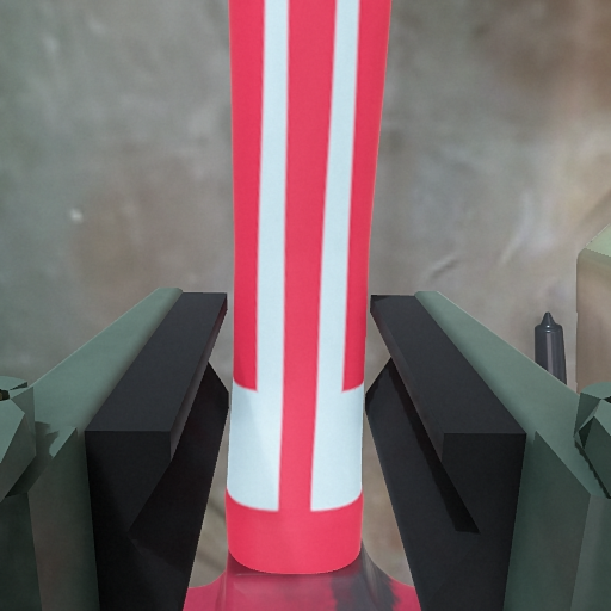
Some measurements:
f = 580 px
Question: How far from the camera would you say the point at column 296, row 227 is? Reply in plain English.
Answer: The estimated depth of the point at column 296, row 227 from the camera is 0.085m.

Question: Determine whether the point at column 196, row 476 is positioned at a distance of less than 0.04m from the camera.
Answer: No.

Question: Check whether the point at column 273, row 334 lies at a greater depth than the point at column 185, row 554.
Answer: Yes.

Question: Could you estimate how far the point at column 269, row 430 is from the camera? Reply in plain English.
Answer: Along the camera's viewing axis, the point at column 269, row 430 is 0.094m out.

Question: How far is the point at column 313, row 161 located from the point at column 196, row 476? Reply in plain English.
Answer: Straight-line distance, the point at column 313, row 161 to the point at column 196, row 476: 0.045m.

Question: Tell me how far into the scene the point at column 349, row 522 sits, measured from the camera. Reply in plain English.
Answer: From the lens, the point at column 349, row 522 is about 0.099m away.

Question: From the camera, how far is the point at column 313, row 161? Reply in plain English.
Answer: The depth of the point at column 313, row 161 is 0.082m.

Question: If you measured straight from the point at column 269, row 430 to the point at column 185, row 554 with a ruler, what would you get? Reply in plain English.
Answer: As the crow flies, the point at column 269, row 430 to the point at column 185, row 554 is 0.033m.

